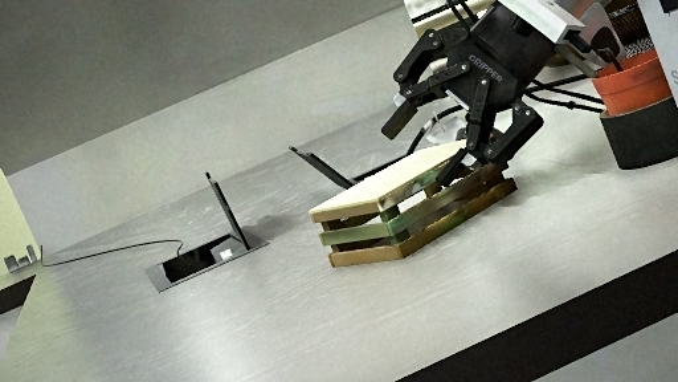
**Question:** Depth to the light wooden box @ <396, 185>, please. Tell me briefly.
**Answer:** The light wooden box @ <396, 185> has a depth from the camera of 115.8 cm.

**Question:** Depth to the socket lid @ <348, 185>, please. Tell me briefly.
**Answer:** The socket lid @ <348, 185> has a depth from the camera of 154.5 cm.

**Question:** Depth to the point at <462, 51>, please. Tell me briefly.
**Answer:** The point at <462, 51> has a depth from the camera of 118.7 cm.

